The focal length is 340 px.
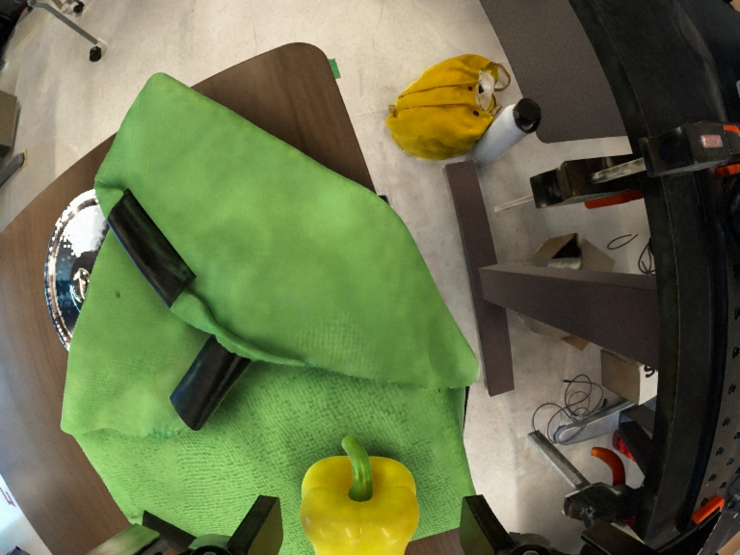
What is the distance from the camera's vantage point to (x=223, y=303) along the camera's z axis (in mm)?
115

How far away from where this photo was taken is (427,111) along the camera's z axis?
2.292ft

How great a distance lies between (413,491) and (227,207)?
131 millimetres

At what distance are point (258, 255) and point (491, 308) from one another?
0.76 m

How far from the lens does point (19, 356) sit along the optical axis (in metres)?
0.14

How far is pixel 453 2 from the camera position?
77.9 cm

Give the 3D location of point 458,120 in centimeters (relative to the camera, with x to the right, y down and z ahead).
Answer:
(20.2, -35.9, 69.9)

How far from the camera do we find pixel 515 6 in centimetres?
76.9

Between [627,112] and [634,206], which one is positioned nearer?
[627,112]

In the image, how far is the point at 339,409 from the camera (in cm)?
13.4

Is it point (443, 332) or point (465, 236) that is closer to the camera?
point (443, 332)

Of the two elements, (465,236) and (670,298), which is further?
(465,236)

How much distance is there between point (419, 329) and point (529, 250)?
2.633 feet

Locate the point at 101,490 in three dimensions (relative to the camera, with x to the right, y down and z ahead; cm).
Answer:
(-18.2, 14.5, 14.4)

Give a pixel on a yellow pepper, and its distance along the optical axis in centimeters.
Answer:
[351,490], 10.7 centimeters

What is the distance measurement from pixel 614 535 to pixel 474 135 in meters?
0.81

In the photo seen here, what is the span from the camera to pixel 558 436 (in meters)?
0.82

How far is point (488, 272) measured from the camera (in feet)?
2.25
